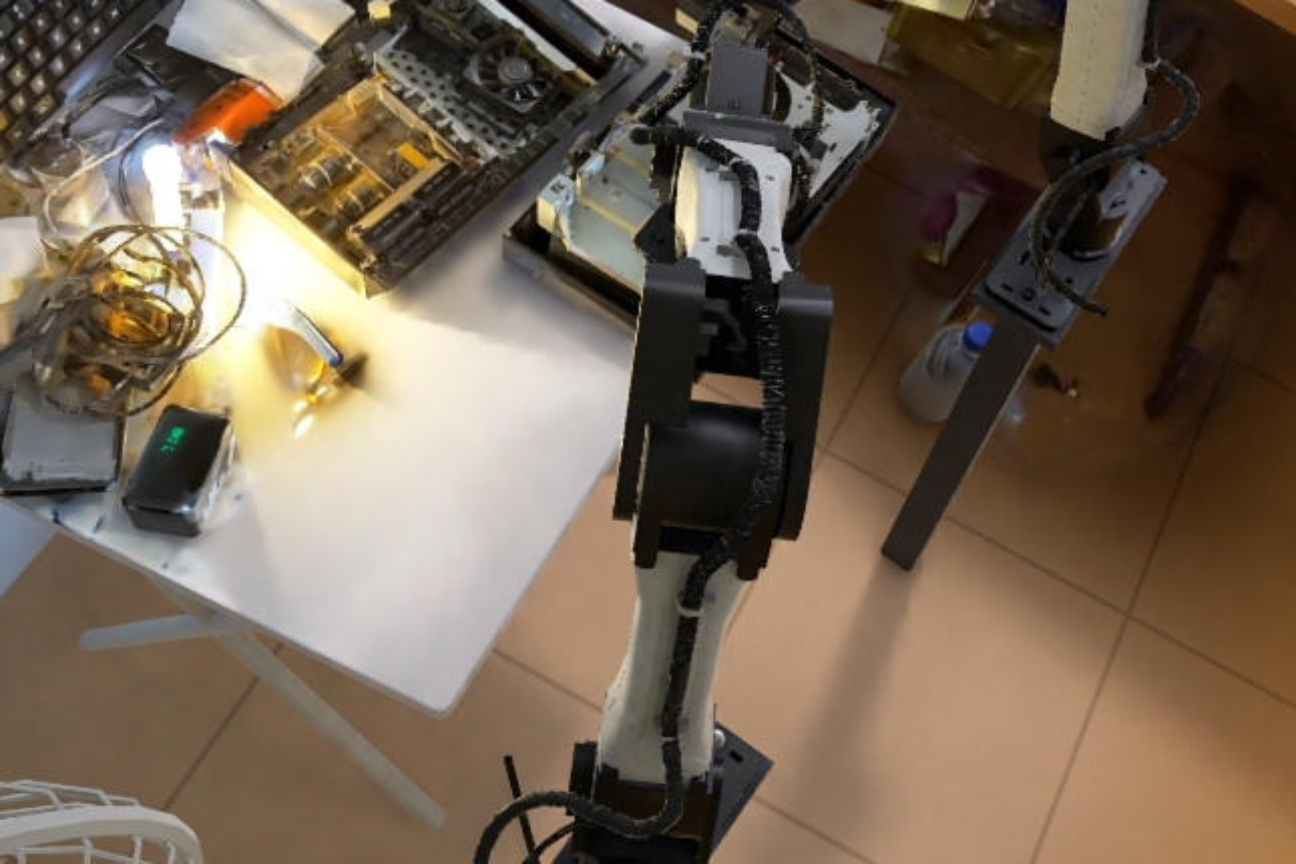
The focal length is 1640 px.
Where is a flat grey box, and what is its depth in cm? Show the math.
Location: (57, 453)
Edges: (6, 432), (124, 449)
Span in the image = √((124 − 6)² + (449 − 432)²) = 119 px
True span ≈ 7.8 cm
Depth = focal length × true span ÷ span in the image = 1640 × 7.8 ÷ 119 = 107.5 cm
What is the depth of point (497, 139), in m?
1.33
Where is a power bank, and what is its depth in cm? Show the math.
Location: (195, 441)
Edges: (155, 532), (205, 410)
Span in the image = √((205 − 155)² + (532 − 410)²) = 132 px
True span ≈ 8.8 cm
Depth = focal length × true span ÷ span in the image = 1640 × 8.8 ÷ 132 = 109.3 cm
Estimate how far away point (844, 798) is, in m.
1.77
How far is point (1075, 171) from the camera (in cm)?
120.5
